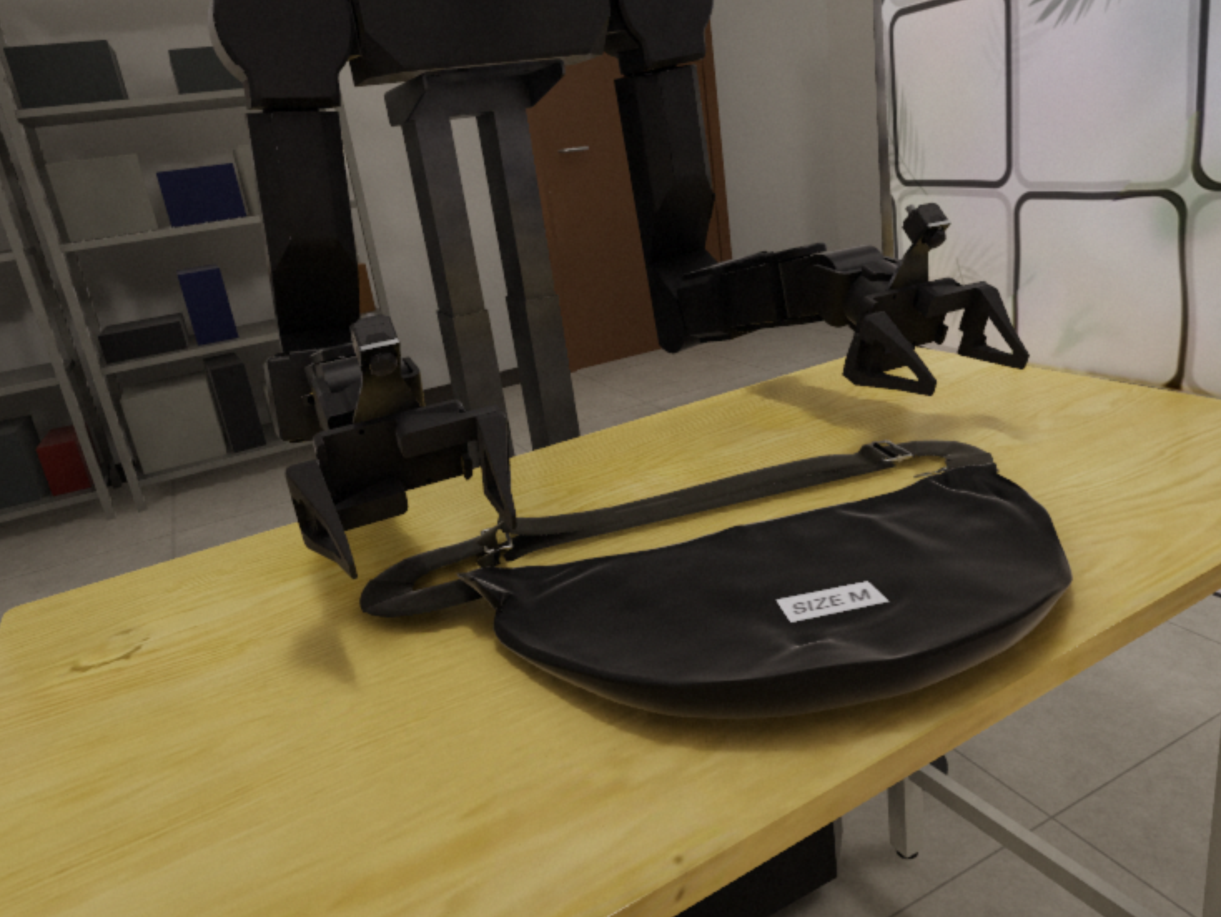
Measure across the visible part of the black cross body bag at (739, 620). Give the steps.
Physical span ≈ 33.3 cm
Endpoints: (534, 665), (1062, 550)
Span in the image = √((1062 − 534)² + (665 − 550)²) = 540 px
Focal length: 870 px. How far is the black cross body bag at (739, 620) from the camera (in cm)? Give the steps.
Distance from the camera = focal length × physical span / span in the image = 870 × 33.3 / 540 = 53.6 cm
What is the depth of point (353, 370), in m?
0.645
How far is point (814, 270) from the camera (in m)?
0.830
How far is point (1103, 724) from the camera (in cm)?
147.6
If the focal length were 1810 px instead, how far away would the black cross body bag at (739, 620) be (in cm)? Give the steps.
Distance from the camera = focal length × physical span / span in the image = 1810 × 33.3 / 540 = 111.6 cm
